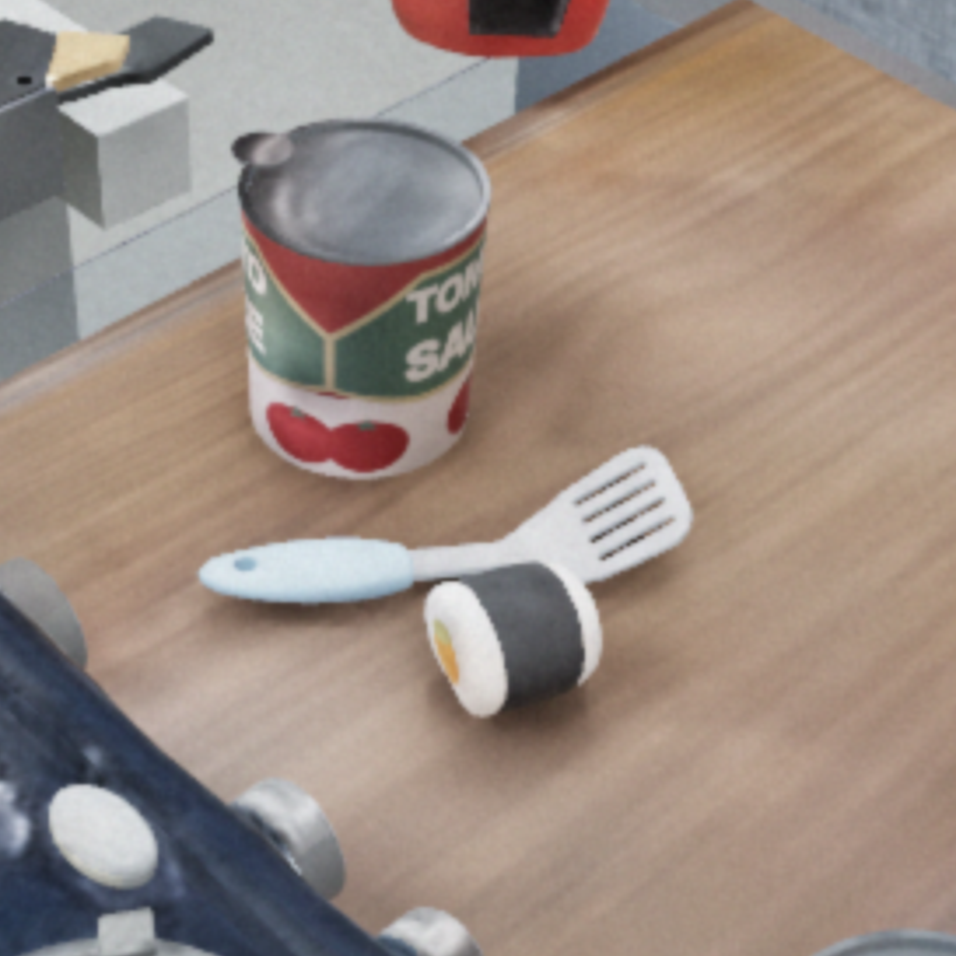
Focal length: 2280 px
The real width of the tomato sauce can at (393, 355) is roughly 6.0 centimetres.
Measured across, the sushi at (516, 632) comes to 3.8 centimetres.
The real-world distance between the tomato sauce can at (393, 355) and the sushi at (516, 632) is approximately 9.0 centimetres.
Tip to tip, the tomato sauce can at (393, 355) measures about 9.4 centimetres.
